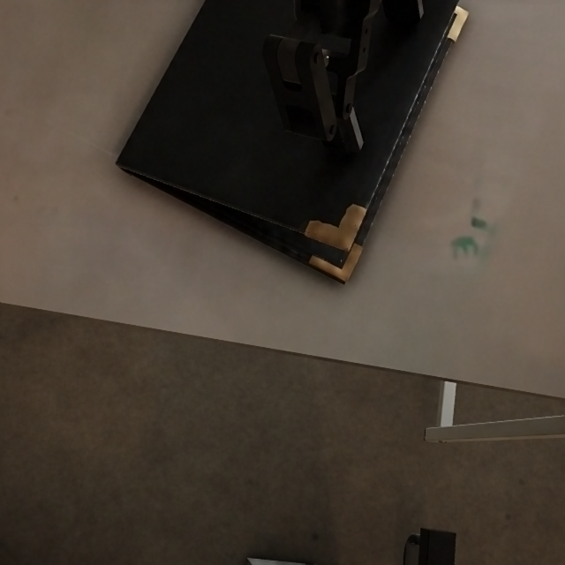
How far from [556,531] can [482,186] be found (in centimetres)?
89.7

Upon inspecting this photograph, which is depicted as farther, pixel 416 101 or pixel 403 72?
pixel 416 101

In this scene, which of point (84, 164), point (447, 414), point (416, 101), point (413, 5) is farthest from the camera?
point (447, 414)

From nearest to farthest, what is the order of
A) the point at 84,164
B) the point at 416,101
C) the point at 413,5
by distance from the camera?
the point at 413,5 → the point at 84,164 → the point at 416,101

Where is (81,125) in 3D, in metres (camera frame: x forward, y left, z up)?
(0.484, 0.126, 0.098)

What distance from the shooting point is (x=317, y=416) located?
1209 mm

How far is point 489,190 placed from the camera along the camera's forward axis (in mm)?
518

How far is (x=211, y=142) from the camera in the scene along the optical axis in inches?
17.96

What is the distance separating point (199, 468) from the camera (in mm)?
1165

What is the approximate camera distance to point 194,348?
3.944ft

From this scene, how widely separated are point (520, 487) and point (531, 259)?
0.828 metres

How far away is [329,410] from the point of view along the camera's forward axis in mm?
1214

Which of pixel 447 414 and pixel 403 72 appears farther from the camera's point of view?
pixel 447 414

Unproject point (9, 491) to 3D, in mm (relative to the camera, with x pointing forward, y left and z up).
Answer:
(1117, 394, -301)

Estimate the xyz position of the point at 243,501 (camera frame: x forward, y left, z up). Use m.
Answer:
(1.164, 0.059, -0.330)

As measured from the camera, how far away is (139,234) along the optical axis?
47.5 centimetres

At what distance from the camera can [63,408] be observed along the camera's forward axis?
115.3 cm

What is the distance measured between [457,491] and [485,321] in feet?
2.607

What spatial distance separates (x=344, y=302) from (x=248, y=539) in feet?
2.523

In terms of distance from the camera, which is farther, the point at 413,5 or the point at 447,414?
the point at 447,414

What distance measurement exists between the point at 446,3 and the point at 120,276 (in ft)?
0.838

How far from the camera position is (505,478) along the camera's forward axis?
1234 mm

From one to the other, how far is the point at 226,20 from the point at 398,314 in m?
0.214
